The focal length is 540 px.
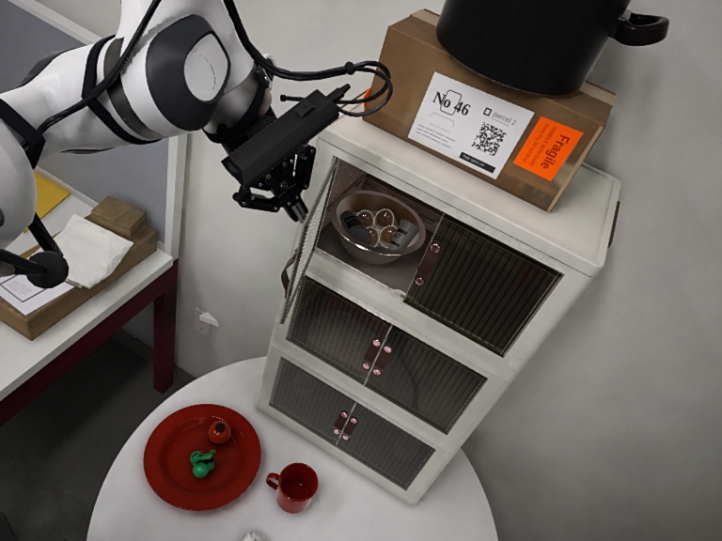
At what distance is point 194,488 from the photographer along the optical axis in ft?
3.89

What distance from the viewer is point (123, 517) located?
1.11 meters

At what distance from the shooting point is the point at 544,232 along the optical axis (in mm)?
772

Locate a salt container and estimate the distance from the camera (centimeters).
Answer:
[399,239], 102.0 centimeters

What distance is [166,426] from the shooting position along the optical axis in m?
1.25

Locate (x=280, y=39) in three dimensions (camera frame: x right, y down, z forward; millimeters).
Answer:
(-174, -499, 1157)

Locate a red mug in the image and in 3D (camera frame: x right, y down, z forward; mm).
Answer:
(290,482), at (-164, 496, 1252)

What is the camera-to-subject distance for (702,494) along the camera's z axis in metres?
1.26

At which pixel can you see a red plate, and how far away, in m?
(241, 462), 1.250 m

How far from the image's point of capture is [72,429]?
1.95 meters

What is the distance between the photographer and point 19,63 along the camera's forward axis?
59.37 inches

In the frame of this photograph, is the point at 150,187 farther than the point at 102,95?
Yes

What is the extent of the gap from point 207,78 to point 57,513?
5.902 ft

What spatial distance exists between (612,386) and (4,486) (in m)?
1.88

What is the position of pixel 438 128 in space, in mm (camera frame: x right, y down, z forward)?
(118, -217, 817)

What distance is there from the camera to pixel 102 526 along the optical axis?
1.09m

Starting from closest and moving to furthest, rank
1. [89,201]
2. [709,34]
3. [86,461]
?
[709,34] → [89,201] → [86,461]

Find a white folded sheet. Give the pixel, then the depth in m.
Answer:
[82,237], 1.484 m

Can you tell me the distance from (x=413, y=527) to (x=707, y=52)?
1.11 metres

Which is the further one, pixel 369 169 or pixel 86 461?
pixel 86 461

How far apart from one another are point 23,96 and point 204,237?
1.19m
